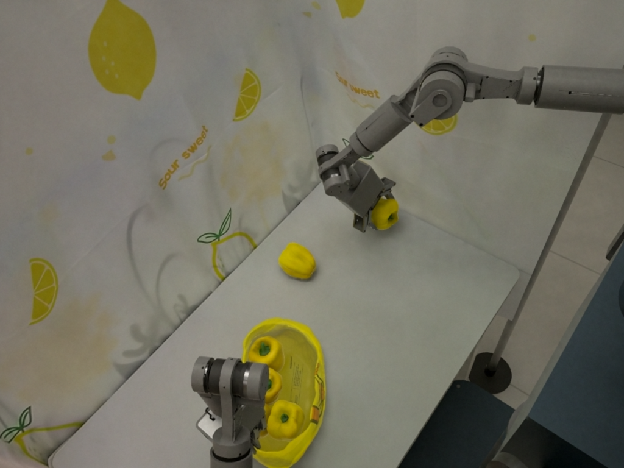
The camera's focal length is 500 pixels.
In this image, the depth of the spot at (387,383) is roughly 1050 millimetres.
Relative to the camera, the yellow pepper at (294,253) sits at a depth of 1192 millimetres.
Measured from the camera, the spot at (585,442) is 462 millimetres away.
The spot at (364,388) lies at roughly 1050 millimetres from the camera.
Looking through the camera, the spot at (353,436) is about 996 millimetres away.
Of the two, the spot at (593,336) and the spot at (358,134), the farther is the spot at (358,134).
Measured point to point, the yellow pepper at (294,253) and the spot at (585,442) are 802 millimetres apart.
